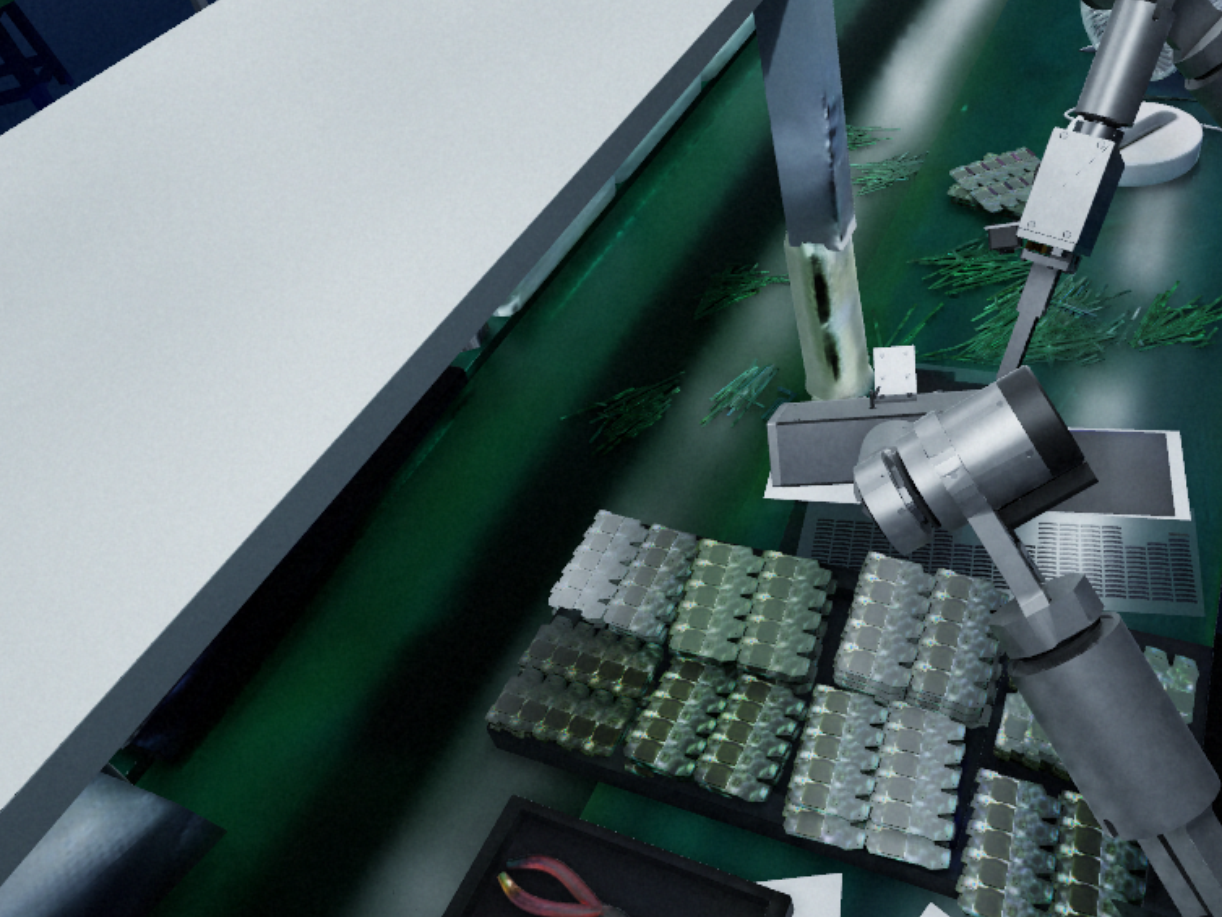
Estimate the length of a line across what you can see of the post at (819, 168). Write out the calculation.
Physical size ≈ 6.4 cm
Edge pixels: (777, 173), (850, 165)
Size in pixels = sqrt((850 - 777)^2 + (173 - 165)^2) = 73 px
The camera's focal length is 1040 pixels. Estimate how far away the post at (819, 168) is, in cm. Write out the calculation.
Depth = focal length * physical size / size in pixels = 1040 * 6.4 / 73 = 91.2 cm
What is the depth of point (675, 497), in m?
1.011
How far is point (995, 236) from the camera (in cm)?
81.8
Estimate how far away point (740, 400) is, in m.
1.091
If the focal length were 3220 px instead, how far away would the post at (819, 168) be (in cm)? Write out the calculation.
Depth = focal length * physical size / size in pixels = 3220 * 6.4 / 73 = 282.3 cm
